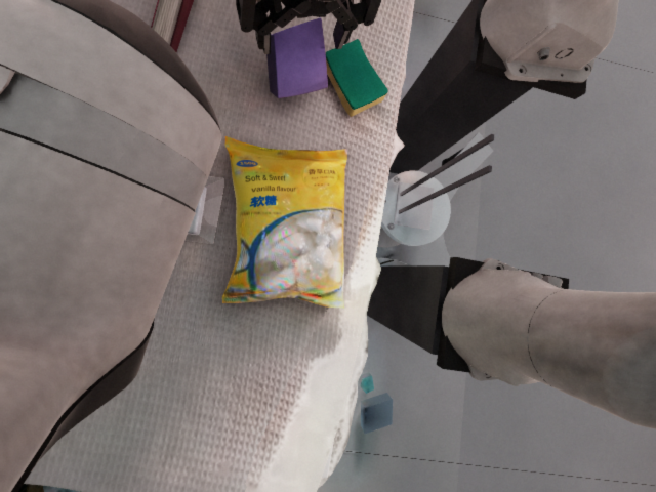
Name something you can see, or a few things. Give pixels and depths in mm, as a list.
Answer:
- purple block (295, 70): 368 mm
- green sponge (361, 85): 426 mm

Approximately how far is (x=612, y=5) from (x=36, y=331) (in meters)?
0.696

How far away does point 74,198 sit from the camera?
9.9 cm

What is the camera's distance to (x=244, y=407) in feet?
1.299

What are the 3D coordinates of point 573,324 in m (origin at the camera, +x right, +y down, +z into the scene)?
(0.225, 0.072, 0.261)

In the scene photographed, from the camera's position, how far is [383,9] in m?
0.472

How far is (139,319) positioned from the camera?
0.130m

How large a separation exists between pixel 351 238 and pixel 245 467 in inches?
13.92

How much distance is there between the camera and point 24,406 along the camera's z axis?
2.41 inches

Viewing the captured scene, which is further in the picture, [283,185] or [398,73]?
[398,73]

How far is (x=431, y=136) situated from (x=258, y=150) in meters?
0.536

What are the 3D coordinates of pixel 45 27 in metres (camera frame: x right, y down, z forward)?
(-0.094, -0.073, 0.094)

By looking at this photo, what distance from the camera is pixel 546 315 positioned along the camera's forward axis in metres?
0.289

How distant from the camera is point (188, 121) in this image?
0.124 m

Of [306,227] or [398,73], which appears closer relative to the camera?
[306,227]

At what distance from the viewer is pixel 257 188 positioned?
0.369 m

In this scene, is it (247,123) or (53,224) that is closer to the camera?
(53,224)

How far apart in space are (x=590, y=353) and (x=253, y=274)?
347mm
